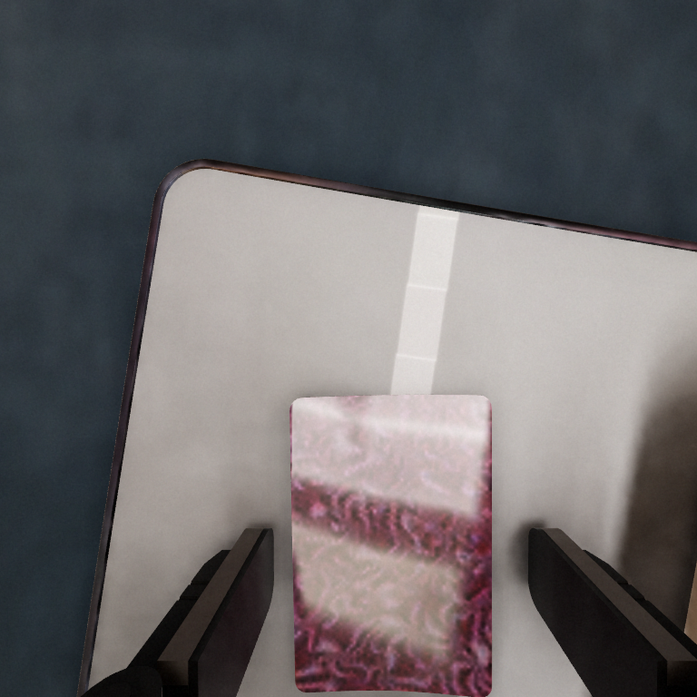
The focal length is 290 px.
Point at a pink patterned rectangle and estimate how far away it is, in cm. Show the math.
Position in the image: (410, 478)
Opposite edges: (390, 395), (390, 690)
Span in pixels = 690 − 395 = 295 px
Real span ≈ 8.7 cm
Depth = focal length × real span ÷ span in pixels = 290 × 8.7 ÷ 295 = 8.6 cm
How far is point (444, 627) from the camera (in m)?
0.086
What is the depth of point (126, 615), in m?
0.088
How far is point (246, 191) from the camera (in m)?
0.086
